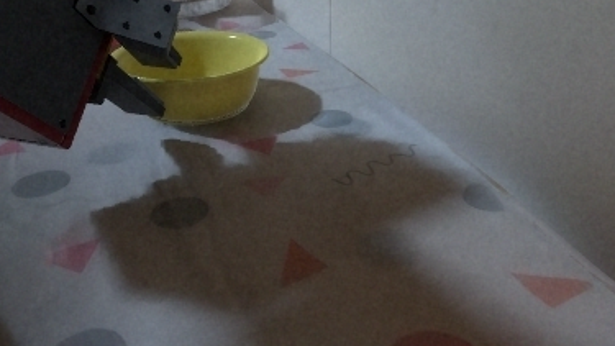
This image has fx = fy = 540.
From the camera's point of view, is the point at (253, 45) or the point at (445, 151) farther away?
point at (253, 45)
Looking at this photo, what's the depth of the point at (568, 43), in cm? Digits only.
29.3
Which one is farther, camera-wise: the point at (282, 0) or the point at (91, 56)?
point at (282, 0)
